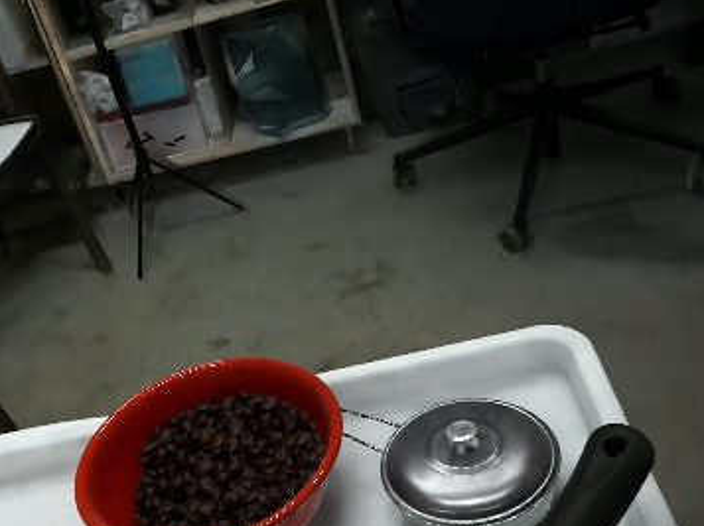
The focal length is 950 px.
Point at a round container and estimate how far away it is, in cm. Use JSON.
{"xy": [521, 525], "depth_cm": 50.0}
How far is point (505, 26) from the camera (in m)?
1.749
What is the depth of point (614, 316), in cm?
174.1
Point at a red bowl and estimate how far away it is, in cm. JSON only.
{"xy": [107, 458], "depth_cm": 58.8}
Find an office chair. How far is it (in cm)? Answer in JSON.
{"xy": [468, 8], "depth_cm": 176.9}
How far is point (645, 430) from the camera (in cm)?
150.3
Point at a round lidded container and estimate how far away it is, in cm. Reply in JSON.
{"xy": [495, 448], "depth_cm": 51.4}
